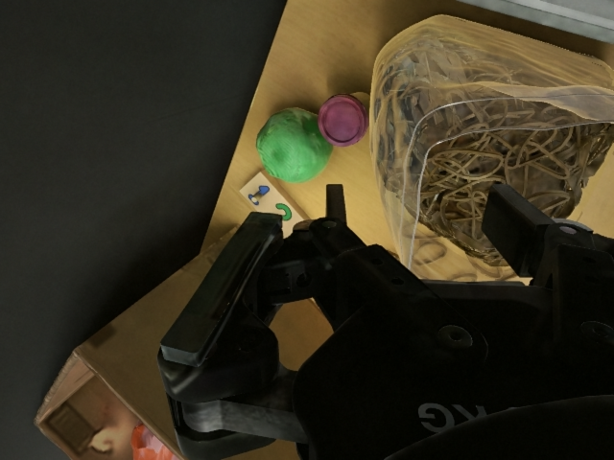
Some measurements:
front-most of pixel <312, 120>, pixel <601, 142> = pixel <601, 142>
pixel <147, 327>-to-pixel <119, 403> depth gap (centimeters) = 26.0
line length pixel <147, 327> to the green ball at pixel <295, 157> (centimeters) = 23.7
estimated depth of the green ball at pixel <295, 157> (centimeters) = 38.0
